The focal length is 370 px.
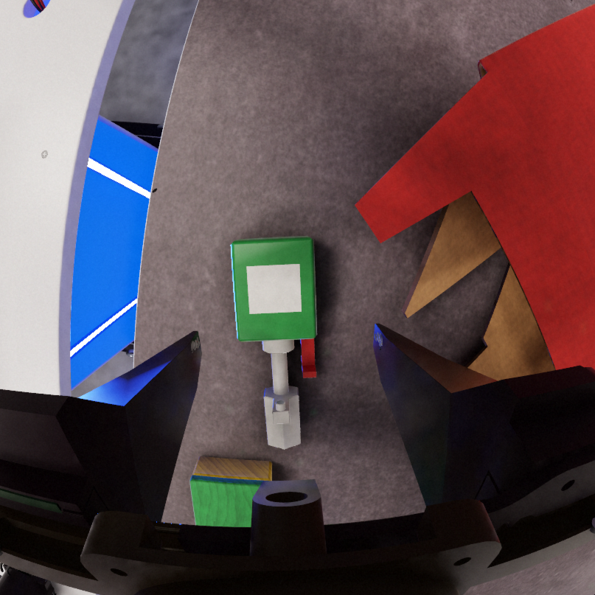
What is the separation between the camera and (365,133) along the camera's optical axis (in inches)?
7.04

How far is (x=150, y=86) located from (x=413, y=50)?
3.060ft

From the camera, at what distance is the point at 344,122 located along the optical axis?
0.18m

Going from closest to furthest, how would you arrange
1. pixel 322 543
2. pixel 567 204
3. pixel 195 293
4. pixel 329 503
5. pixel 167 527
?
pixel 322 543, pixel 167 527, pixel 567 204, pixel 195 293, pixel 329 503

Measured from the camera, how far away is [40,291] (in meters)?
0.19

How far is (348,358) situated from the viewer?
20.1cm

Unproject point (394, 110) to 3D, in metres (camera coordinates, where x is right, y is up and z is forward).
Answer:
(0.052, 0.100, 0.177)

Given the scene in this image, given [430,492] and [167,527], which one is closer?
[167,527]

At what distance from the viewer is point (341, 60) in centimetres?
17.1

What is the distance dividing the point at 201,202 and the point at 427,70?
5.74 inches

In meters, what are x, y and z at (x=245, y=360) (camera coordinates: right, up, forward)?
(-0.029, -0.035, 0.200)

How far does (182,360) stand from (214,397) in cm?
9.6

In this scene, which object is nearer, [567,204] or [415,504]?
[567,204]

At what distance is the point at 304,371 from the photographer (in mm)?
184

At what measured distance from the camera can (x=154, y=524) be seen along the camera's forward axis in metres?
0.06

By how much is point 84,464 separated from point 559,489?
93 mm

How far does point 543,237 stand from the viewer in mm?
122
